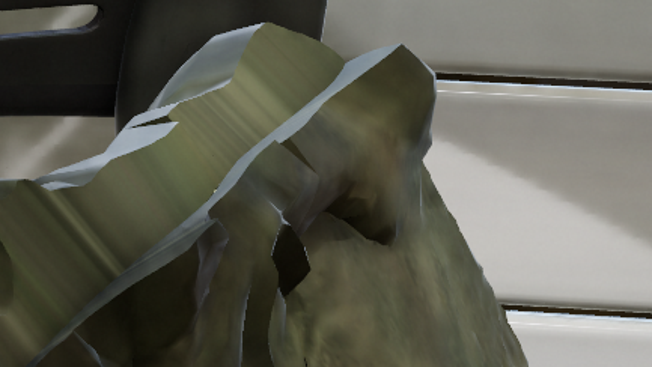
Between the point at (18,86) and the point at (411,160), which is at greater depth?
1: the point at (18,86)
2: the point at (411,160)
1: the point at (18,86)
what is distance between the point at (109,142) and the point at (285,245)
1: 14.8 inches
2: 7.9 inches
1: 14.8 inches
which is nearer, the point at (109,142) or the point at (247,65)
1: the point at (109,142)
2: the point at (247,65)
2: the point at (247,65)
Depth-wise, the point at (285,245) or the point at (270,36): which comes first?
1: the point at (270,36)
2: the point at (285,245)
2: the point at (285,245)
The point at (137,146): more than 30 inches from the lens or not?
1: No
2: Yes
1: No
How far is the point at (18,86) to the point at (270,36)?
1: 6.5 inches
2: 4.3 inches
1: 6.5 inches
How distant is the point at (247,65) from the point at (137,146)?
1: 1.6 inches
2: 14.0 inches
3: 3.3 inches
4: 6.8 inches
1: 1.6 inches
